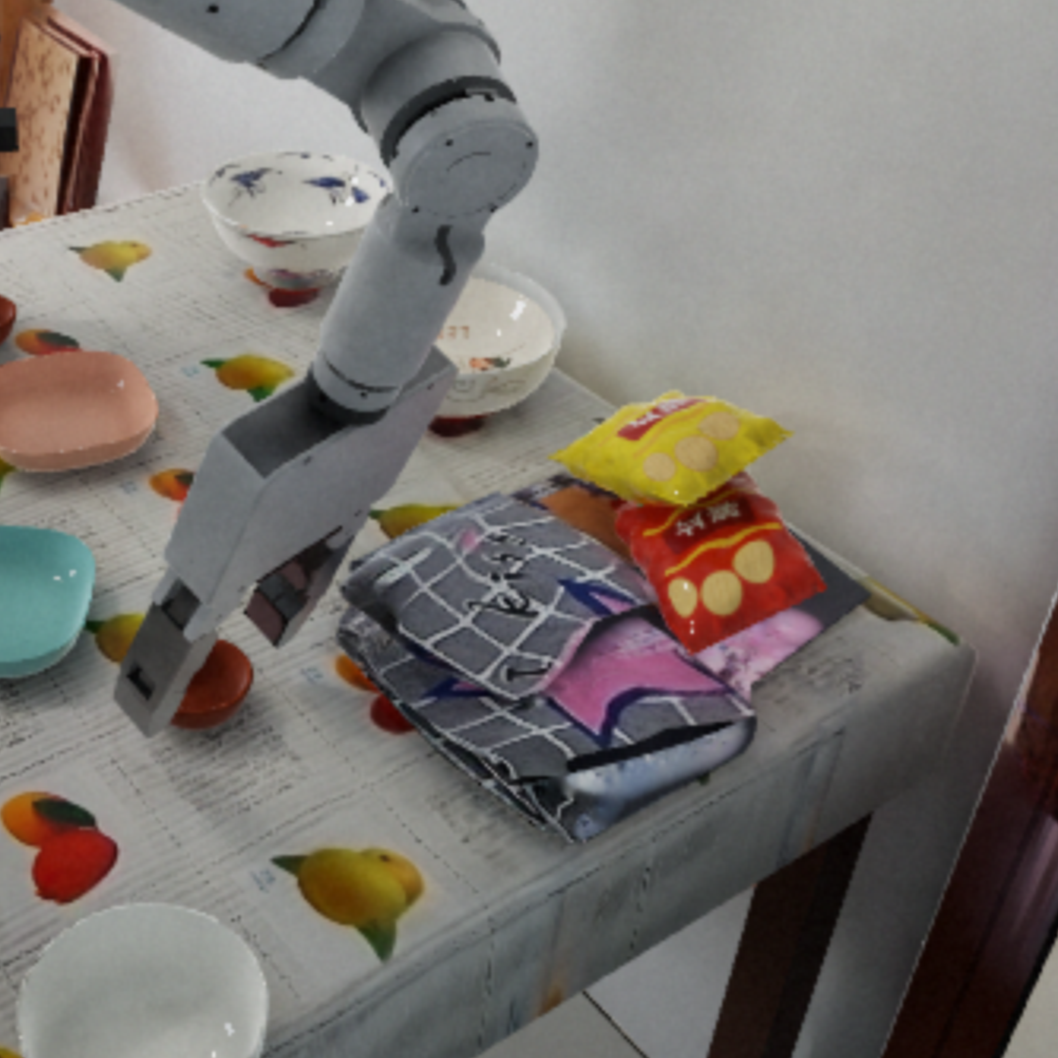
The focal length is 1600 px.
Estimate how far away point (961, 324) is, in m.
1.099
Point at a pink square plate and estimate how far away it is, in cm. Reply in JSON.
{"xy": [112, 391], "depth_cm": 136.9}
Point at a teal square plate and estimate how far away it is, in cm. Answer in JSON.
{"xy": [26, 612], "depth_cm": 113.3}
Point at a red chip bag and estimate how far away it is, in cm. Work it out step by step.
Location: (711, 559)
Endpoints: (646, 581), (781, 513)
Span in the image = √((781 - 646)² + (581 - 513)²) = 151 px
Real span ≈ 10.8 cm
Depth = focal length × real span / span in the image = 1600 × 10.8 / 151 = 114.4 cm
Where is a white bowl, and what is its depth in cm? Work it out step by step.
Location: (96, 1037)
Endpoints: (15, 1027), (266, 1027)
Span in the image = 266 - 15 = 251 px
Real span ≈ 12.5 cm
Depth = focal length × real span / span in the image = 1600 × 12.5 / 251 = 79.7 cm
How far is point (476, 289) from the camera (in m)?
1.449
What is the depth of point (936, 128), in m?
1.070
